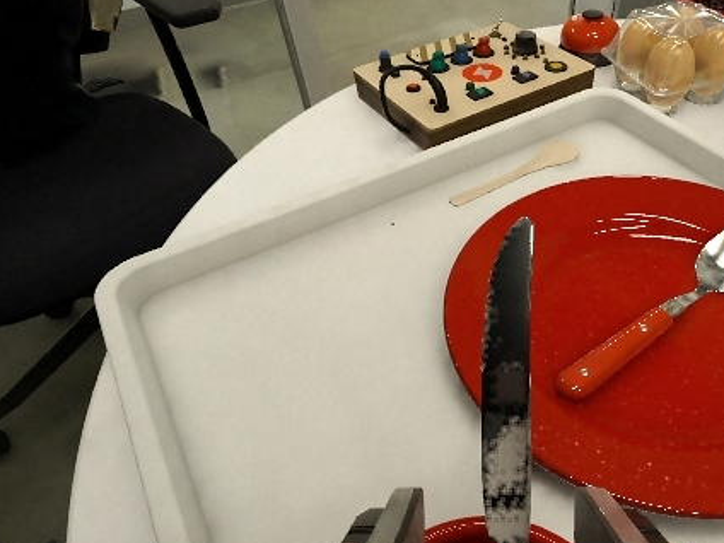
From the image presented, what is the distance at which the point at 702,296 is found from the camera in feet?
1.03

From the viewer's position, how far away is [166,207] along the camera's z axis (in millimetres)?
979

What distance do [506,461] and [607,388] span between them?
0.14 metres

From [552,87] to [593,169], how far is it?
0.369 ft

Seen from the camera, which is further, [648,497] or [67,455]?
[67,455]

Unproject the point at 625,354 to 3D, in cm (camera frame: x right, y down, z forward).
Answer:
(15.0, 4.7, 28.4)

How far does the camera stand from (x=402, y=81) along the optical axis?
21.29 inches

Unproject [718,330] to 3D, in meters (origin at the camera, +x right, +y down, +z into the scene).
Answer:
(0.216, 0.035, 0.293)

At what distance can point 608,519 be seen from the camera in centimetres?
9.4

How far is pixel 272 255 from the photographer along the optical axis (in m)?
0.42

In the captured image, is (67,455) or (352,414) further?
(67,455)

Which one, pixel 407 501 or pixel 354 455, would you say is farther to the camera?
pixel 354 455

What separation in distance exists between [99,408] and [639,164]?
425 millimetres

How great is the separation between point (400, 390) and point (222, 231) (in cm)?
17.5

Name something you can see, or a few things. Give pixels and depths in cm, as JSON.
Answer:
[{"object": "knife", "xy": [513, 478], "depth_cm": 16.9}, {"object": "clear food carton", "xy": [653, 40], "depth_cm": 45.8}]

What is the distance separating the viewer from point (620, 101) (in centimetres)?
46.1

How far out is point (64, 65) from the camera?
3.740 feet

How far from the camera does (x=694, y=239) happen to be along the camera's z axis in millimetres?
346
